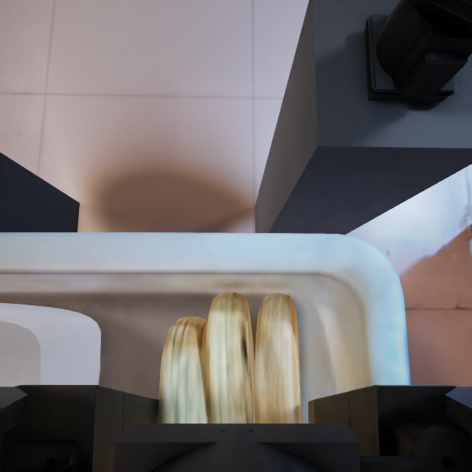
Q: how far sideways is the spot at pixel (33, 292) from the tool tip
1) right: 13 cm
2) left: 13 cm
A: 2) left: 13 cm
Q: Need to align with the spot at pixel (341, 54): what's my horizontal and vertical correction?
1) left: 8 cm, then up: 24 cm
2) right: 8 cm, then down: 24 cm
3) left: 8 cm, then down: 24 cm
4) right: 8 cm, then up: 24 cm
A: 4) right: 8 cm, then up: 24 cm
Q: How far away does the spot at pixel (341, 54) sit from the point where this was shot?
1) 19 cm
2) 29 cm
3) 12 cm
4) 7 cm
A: 2) 29 cm
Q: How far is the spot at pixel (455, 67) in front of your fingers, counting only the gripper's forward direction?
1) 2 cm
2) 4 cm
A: 2) 4 cm
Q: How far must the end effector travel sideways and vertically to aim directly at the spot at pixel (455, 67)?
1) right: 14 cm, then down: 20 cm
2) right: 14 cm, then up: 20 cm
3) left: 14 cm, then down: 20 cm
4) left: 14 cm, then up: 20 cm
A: 2) right: 14 cm, then up: 20 cm
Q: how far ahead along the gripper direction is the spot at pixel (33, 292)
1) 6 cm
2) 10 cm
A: 1) 6 cm
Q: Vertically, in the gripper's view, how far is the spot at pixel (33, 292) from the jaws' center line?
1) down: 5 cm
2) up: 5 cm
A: 2) up: 5 cm
